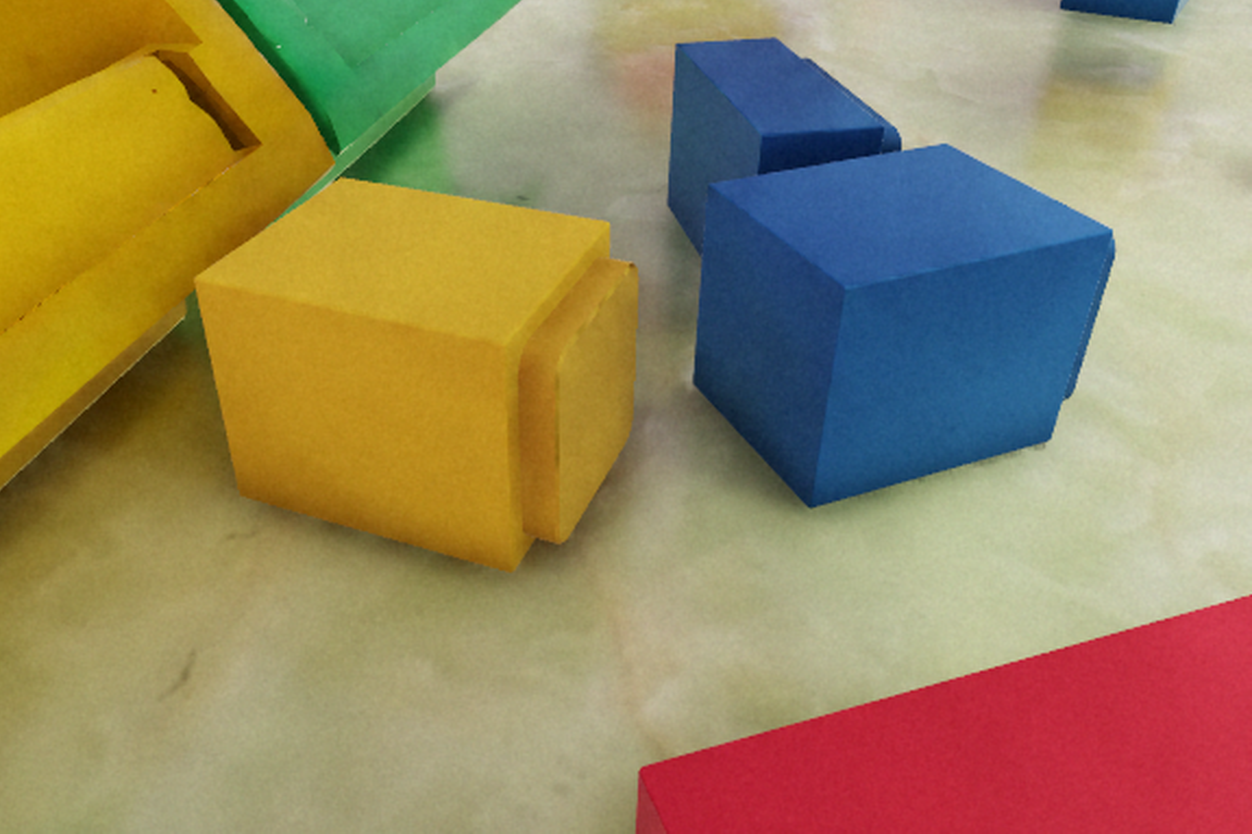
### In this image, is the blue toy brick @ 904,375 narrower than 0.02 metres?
no

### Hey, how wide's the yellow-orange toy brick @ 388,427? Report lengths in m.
Probably around 0.052 metres.

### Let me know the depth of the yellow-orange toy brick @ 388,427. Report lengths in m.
The depth is 0.123 metres.

